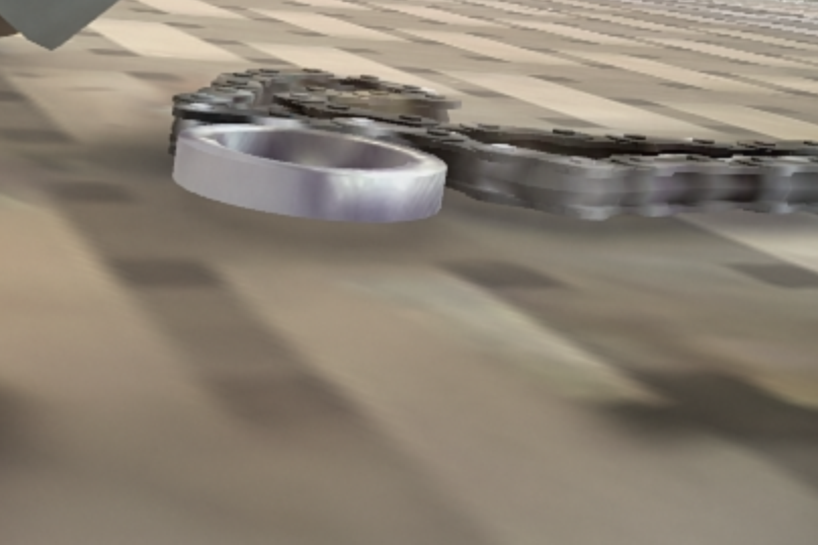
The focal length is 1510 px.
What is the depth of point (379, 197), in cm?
19.5
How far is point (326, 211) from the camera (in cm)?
19.4
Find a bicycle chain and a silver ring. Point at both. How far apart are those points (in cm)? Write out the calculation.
Bicycle chain: at (565, 187), depth ≈ 21.6 cm
Silver ring: at (207, 169), depth ≈ 20.1 cm
Offset in the image plane ≈ 5.1 cm
Depth offset = 21.6 − 20.1 = 1.5 cm
Straight-line distance = √(offset in the image plane² + depth offset²) = √(5.1² + 1.5²) = 5.3 cm
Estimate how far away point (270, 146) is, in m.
0.23
